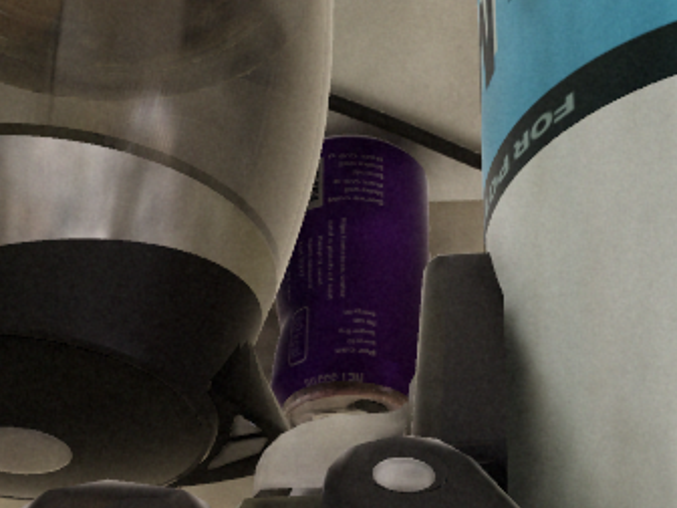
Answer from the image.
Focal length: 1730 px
The distance from the spot at (144, 333) to the black power cord @ (456, 150) is 31.2cm.
Out of the black power cord @ (456, 150) and the spot at (651, 39), closest to the camera is the spot at (651, 39).
Comparing the spot at (123, 158) with the spot at (321, 394), the nearer to the camera is the spot at (123, 158).
The picture puts the spot at (246, 327) at a depth of 48.4cm.
The spot at (144, 333) sits 44.6cm from the camera.
Between the spot at (617, 460) and the spot at (89, 412), the nearer to the camera turns out to be the spot at (617, 460).
